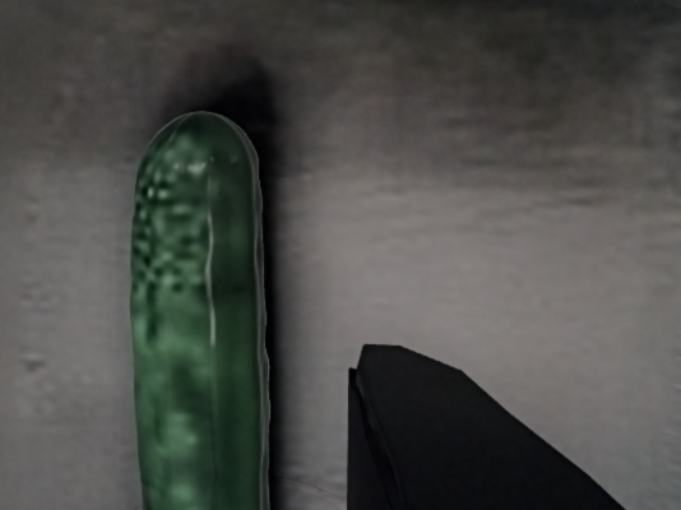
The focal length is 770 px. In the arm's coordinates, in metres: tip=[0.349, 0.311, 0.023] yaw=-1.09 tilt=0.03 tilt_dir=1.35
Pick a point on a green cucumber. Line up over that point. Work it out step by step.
Green cucumber: at (197, 232)
Where the gripper would land: (168, 385)
Error right in the picture ≈ 0.004 m
Error up in the picture ≈ 0.021 m
Picture right, in the arm's axes = (cos(yaw), sin(yaw)) = (cos(-1.09), sin(-1.09)) = (0.462, -0.887)
Picture up, in the arm's axes = (-sin(yaw), cos(yaw)) = (0.887, 0.462)
Move = error right × picture right + error up × picture up = 0.004 × (0.462, -0.887) + 0.021 × (0.887, 0.462) = (0.020, 0.006) m
Target = tip + move = (0.349, 0.311) + (0.020, 0.006) = (0.369, 0.317) m
Distance to move = √(0.020² + 0.006²) = 0.021 m
Already lined up (within 0.02 m)? 0.021 ≥ 0.02, so no
